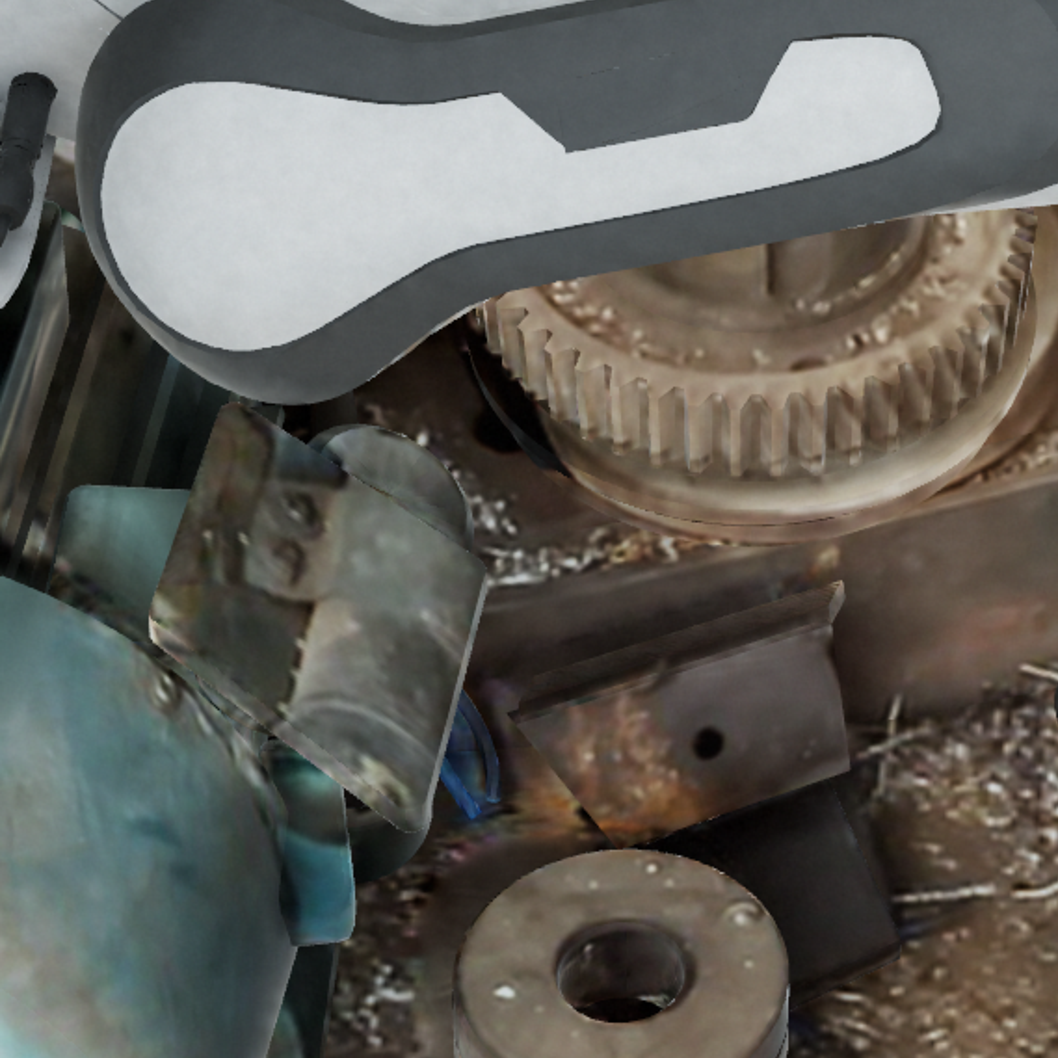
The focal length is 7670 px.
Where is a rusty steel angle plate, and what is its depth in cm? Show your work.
Pixel: (731, 705)
Endpoints: (554, 769), (838, 681)
Size in the image = √((838 − 554)² + (769 − 681)²) = 297 px
True size ≈ 8.5 cm
Depth = focal length × true size ÷ size in the image = 7670 × 8.5 ÷ 297 = 219.5 cm
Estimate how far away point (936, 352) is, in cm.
211.1
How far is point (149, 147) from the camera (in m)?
1.744
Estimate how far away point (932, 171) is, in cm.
169.0
